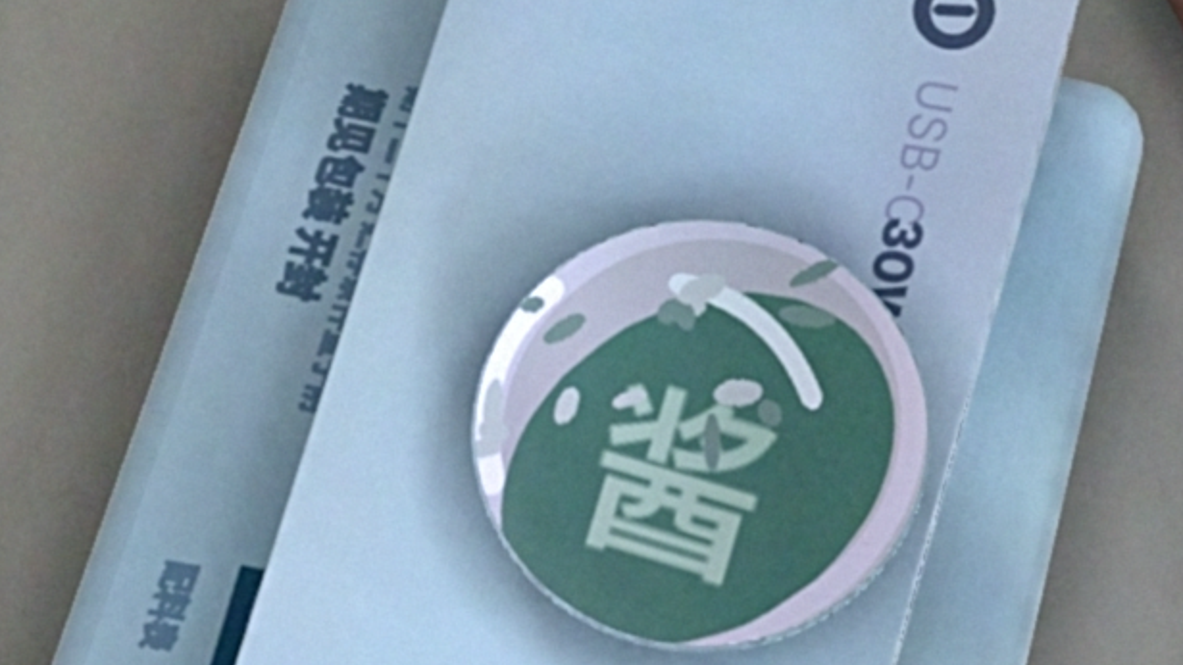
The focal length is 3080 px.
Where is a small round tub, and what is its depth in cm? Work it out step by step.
Location: (645, 371)
Edges: (471, 436), (931, 436)
Span in pixels = 931 - 471 = 460 px
Real span ≈ 4.2 cm
Depth = focal length · real span / span in pixels = 3080 · 4.2 / 460 = 28.1 cm
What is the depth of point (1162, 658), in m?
0.371
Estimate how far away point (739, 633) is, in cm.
27.5
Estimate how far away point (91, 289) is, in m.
0.387
